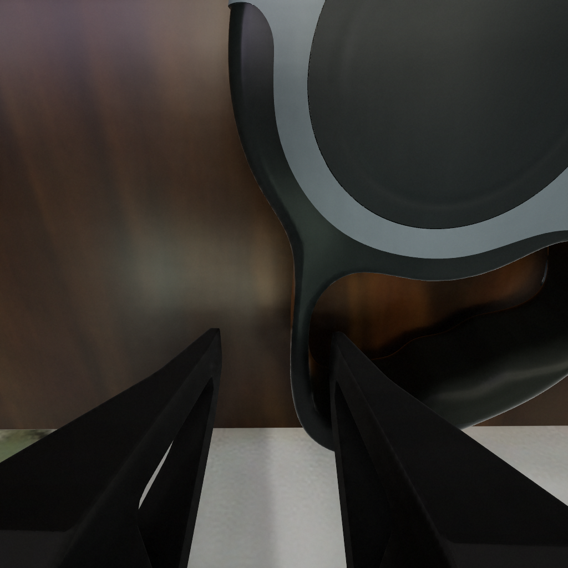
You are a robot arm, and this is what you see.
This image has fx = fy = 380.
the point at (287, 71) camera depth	2.7 inches
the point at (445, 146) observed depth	2.9 inches
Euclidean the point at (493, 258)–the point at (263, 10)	2.7 inches
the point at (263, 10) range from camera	2.6 inches
